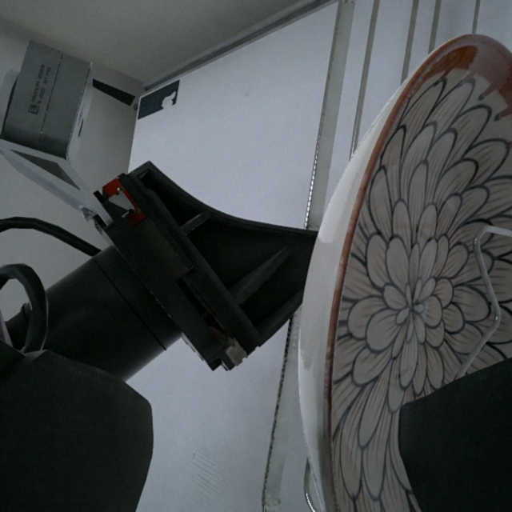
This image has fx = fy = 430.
Operator: Is the silver wire dish rack at column 346, row 13 to the gripper's left or to its right?
Robot: Right.
Operator: Determine the axial distance between the fingertips and the silver wire dish rack at column 346, row 13.
Robot: 192 mm.
Operator: you're the gripper. is point column 296, row 250 less than 73 mm from your fingertips? Return a boolean.
Robot: False
Operator: What three-part shift, in the hand's frame, reaches point column 384, row 510?
Robot: Right by 47 mm / down by 80 mm / forward by 39 mm.
